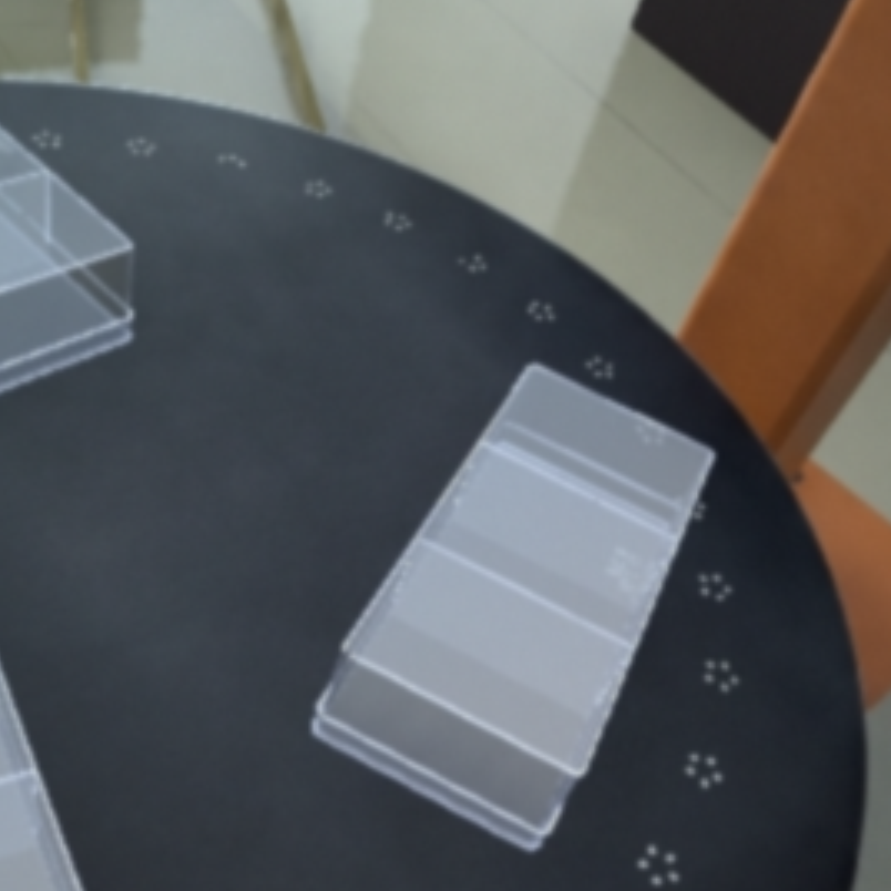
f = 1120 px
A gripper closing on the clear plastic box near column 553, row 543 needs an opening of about 10 cm.
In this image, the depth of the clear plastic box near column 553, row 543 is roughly 46 cm.
